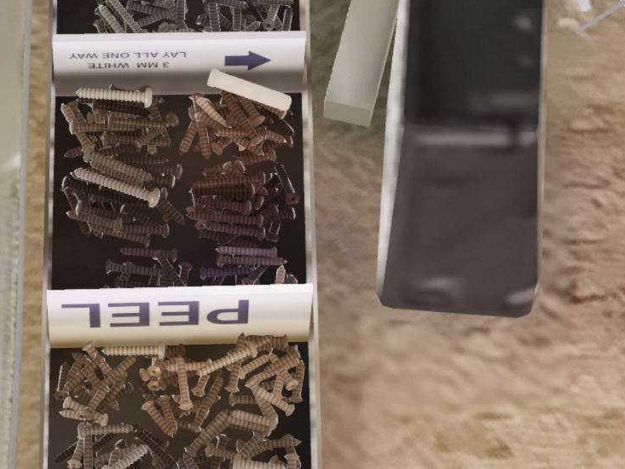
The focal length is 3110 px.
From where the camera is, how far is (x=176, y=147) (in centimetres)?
119.7

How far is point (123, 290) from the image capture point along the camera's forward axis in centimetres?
112.1

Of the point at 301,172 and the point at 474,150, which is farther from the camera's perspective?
the point at 301,172

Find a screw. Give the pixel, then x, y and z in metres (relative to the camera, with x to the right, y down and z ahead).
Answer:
[88, 431], at (-0.080, 0.071, 1.115)

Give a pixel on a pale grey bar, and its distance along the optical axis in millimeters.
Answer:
(373, 7), 1222 millimeters

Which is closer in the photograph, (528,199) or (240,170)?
(528,199)

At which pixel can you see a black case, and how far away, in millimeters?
[457, 176], 1078 millimeters

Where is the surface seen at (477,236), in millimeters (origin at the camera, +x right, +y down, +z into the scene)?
(59, 1, 1113)

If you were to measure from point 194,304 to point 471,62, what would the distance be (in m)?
0.14

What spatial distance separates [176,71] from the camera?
119.5 centimetres

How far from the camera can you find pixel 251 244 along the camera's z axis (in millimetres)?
1174

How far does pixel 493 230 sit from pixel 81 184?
0.17 m

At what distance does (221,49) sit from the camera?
1.18 meters

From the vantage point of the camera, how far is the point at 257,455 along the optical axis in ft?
3.72

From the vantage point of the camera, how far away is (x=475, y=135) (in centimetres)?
105.6

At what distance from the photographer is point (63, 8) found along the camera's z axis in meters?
1.23

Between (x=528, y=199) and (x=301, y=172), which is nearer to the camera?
(x=528, y=199)

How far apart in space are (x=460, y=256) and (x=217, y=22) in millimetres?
151

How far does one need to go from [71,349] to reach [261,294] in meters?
0.08

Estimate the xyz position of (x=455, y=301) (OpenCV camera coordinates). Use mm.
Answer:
(53, 25, 1156)
